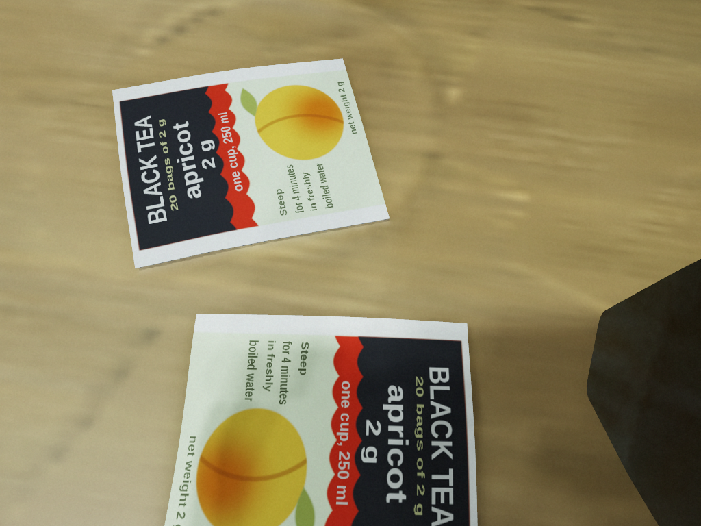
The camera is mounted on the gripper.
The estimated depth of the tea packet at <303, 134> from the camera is 17.9 cm.
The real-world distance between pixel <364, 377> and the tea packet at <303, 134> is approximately 7.0 cm.
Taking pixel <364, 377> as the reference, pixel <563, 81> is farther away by 4.4 cm.
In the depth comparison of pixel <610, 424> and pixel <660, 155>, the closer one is pixel <610, 424>.
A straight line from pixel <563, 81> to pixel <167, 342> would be 13.2 cm long.
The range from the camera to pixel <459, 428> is 14.3 cm.
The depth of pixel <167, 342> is 15.4 cm.
